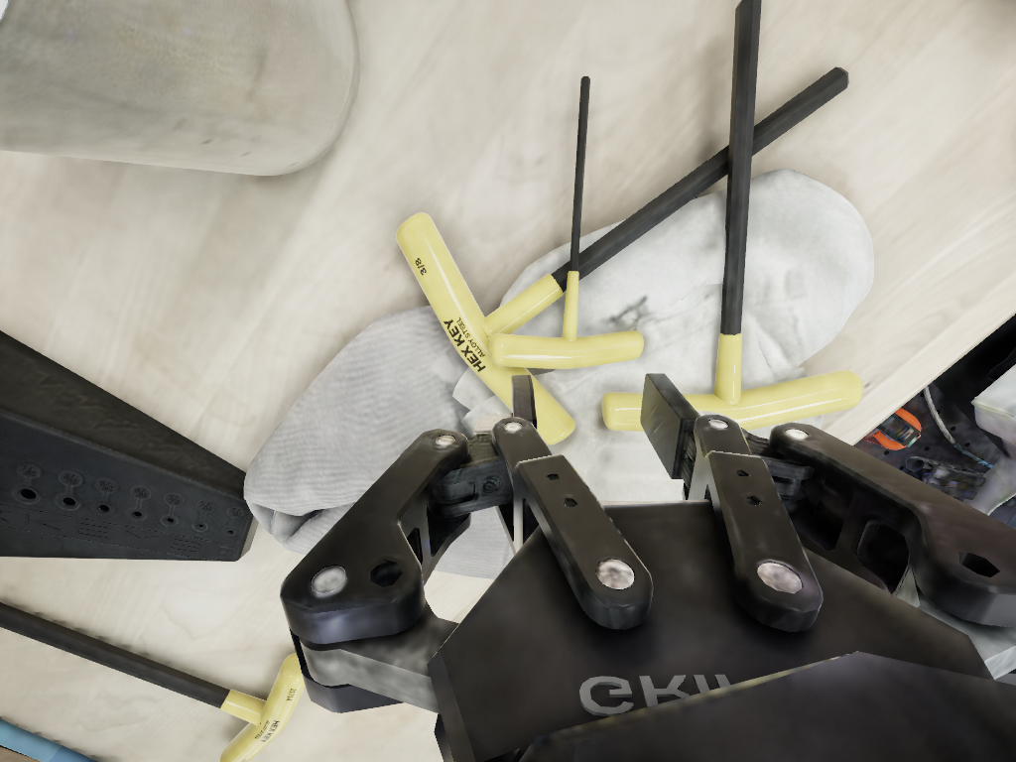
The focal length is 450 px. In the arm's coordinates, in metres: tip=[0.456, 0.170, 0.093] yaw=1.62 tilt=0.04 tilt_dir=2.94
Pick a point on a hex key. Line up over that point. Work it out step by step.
Hex key: pixel (542, 356)
Going straight down, the gripper lands at: (567, 356)
Offset right in the image ≈ -0.012 m
Offset up in the image ≈ 0.001 m
Image right, in the arm's axes = (cos(yaw), sin(yaw)) = (cos(1.62), sin(1.62)) = (-0.049, 0.999)
Image up, in the arm's axes = (-sin(yaw), cos(yaw)) = (-0.999, -0.049)
Move = offset right × image right + offset up × image up = -0.012 × (-0.049, 0.999) + 0.001 × (-0.999, -0.049) = (0.000, -0.012) m
Target = tip + move = (0.456, 0.170) + (0.000, -0.012) = (0.456, 0.158) m
Distance to move = √(0.000² + (-0.012)²) = 0.012 m
Lined up before the move (within 0.02 m)? 0.012 < 0.02, so yes
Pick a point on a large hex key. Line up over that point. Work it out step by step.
Large hex key: pixel (842, 384)
Going straight down, the gripper lands at: (567, 356)
Offset right in the image ≈ 0.138 m
Offset up in the image ≈ -0.019 m
Image right, in the arm's axes = (cos(yaw), sin(yaw)) = (cos(1.62), sin(1.62)) = (-0.049, 0.999)
Image up, in the arm's axes = (-sin(yaw), cos(yaw)) = (-0.999, -0.049)
Move = offset right × image right + offset up × image up = 0.138 × (-0.049, 0.999) + (-0.019) × (-0.999, -0.049) = (0.012, 0.139) m
Target = tip + move = (0.456, 0.170) + (0.012, 0.139) = (0.468, 0.309) m
Distance to move = √(0.012² + 0.139²) = 0.140 m
Lined up before the move (within 0.02 m)? 0.140 ≥ 0.02, so no
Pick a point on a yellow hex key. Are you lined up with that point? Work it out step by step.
Yellow hex key: pixel (277, 705)
Going straight down, the gripper lands at: (567, 356)
Offset right in the image ≈ -0.198 m
Offset up in the image ≈ -0.270 m
Image right, in the arm's axes = (cos(yaw), sin(yaw)) = (cos(1.62), sin(1.62)) = (-0.049, 0.999)
Image up, in the arm's axes = (-sin(yaw), cos(yaw)) = (-0.999, -0.049)
Move = offset right × image right + offset up × image up = -0.198 × (-0.049, 0.999) + (-0.270) × (-0.999, -0.049) = (0.279, -0.185) m
Target = tip + move = (0.456, 0.170) + (0.279, -0.185) = (0.735, -0.015) m
Distance to move = √(0.279² + (-0.185)²) = 0.335 m
Lined up (within 0.02 m)? 0.335 ≥ 0.02, so no
